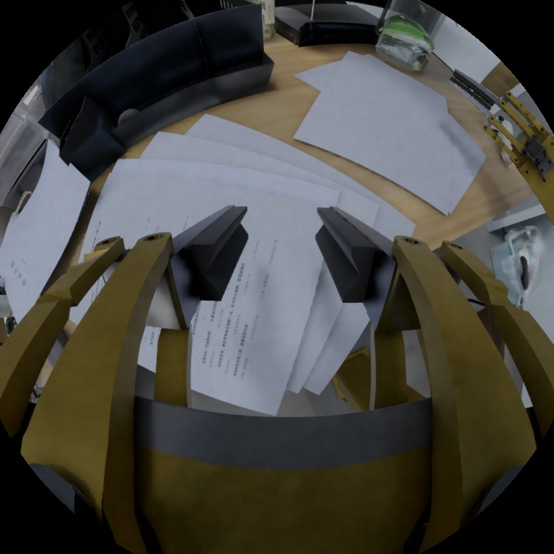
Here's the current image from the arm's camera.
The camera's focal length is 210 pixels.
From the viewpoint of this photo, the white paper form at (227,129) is 8.4 in away.
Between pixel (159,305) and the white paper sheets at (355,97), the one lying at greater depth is the white paper sheets at (355,97).
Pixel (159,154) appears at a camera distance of 8.3 in.
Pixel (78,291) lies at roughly 1.2 in from the camera.
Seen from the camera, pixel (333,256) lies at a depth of 3.5 in.
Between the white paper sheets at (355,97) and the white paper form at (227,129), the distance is 7.4 in.
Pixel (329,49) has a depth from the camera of 9.1 in.
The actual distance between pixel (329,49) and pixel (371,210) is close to 14.3 in.
